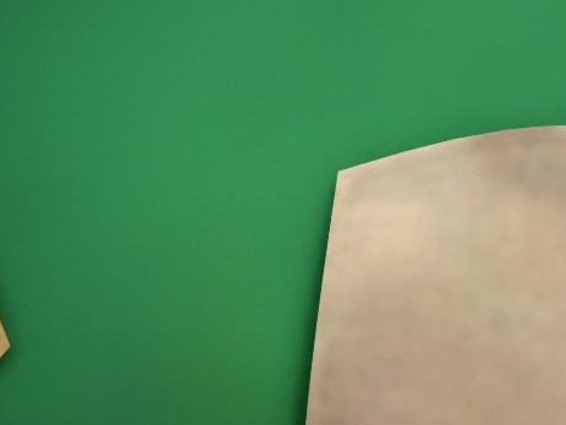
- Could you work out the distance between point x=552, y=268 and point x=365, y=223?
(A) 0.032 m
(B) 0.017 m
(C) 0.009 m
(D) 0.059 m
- A
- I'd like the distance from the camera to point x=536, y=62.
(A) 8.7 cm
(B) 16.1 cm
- B
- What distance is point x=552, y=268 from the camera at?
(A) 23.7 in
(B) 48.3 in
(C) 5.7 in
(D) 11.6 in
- C
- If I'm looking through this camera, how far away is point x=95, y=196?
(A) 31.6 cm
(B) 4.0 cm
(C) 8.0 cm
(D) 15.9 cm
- D
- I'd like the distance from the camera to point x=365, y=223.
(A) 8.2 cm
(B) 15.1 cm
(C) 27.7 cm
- B
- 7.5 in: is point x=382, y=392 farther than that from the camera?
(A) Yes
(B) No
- B
